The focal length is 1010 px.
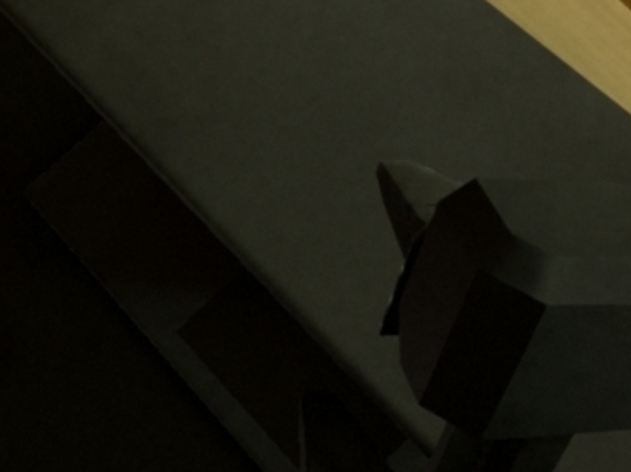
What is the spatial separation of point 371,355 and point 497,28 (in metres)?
0.23

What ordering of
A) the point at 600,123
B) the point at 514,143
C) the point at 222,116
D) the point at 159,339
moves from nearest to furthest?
the point at 222,116, the point at 514,143, the point at 600,123, the point at 159,339

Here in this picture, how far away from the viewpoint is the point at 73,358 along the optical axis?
492 millimetres

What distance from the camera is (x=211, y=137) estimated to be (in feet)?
1.15

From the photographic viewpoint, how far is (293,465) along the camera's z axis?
0.44m

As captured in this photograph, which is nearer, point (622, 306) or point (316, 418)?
point (622, 306)

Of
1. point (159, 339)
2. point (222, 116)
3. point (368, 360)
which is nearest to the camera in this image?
point (368, 360)

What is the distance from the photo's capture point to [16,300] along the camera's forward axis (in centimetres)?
50.8

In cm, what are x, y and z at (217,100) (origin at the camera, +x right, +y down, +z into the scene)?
(-3.5, -4.9, 36.5)

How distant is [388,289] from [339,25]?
0.15 m

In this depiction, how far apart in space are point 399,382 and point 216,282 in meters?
0.19

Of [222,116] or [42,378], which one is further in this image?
[42,378]

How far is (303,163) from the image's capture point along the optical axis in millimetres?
355

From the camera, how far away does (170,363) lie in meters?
0.47

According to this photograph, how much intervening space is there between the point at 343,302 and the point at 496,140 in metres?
0.13

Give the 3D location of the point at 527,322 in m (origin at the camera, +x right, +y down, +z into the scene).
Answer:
(0.035, 0.014, 0.166)

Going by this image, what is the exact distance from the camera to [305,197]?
343mm

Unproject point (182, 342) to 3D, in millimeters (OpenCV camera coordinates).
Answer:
(-61, 49, 468)

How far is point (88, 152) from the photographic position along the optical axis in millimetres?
511

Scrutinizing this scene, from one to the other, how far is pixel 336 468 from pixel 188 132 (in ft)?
0.41

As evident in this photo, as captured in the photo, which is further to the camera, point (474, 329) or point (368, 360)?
point (368, 360)

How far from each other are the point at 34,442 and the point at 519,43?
295mm

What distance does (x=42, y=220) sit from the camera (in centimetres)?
52.0
